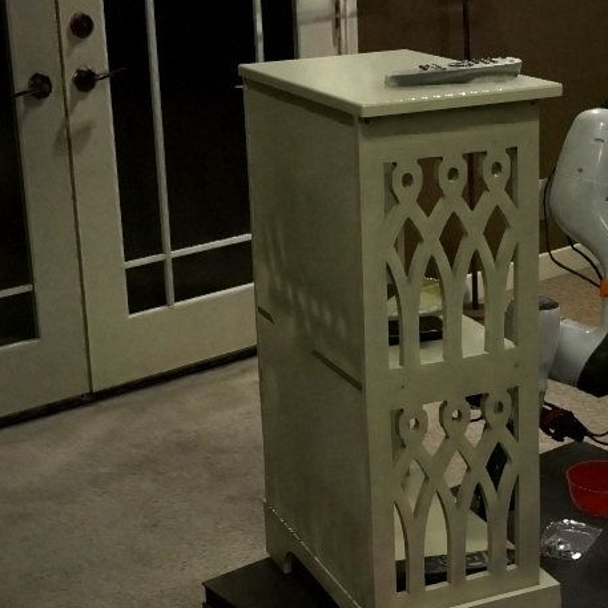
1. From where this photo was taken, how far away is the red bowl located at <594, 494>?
roughly 7.0 ft
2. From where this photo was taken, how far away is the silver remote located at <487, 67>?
roughly 5.3 ft
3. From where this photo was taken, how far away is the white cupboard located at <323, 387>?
roughly 5.8 ft
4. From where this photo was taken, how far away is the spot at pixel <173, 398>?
roughly 12.5 ft
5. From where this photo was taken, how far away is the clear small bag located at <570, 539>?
roughly 6.8 ft
